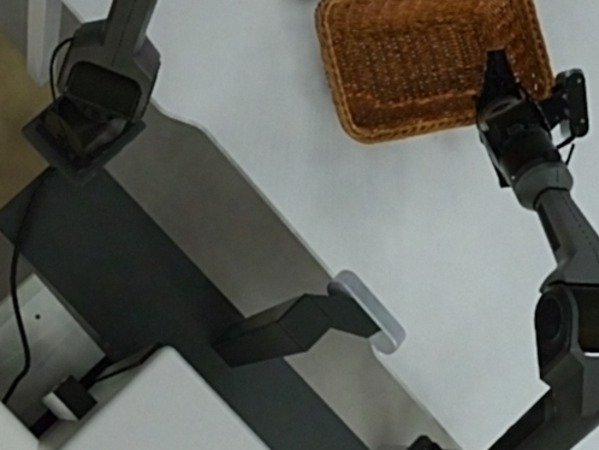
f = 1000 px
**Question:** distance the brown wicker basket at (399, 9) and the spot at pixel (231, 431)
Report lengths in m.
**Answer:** 0.70

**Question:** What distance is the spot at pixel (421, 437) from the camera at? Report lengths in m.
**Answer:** 1.25

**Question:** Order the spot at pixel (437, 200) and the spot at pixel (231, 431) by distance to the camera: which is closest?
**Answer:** spot at pixel (231, 431)

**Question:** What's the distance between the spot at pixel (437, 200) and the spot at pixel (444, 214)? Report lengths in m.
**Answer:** 0.02

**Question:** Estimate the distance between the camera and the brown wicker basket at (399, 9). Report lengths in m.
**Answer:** 1.33

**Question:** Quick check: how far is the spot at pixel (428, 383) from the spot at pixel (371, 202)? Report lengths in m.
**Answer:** 0.25

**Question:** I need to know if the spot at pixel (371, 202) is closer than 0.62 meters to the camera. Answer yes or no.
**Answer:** No

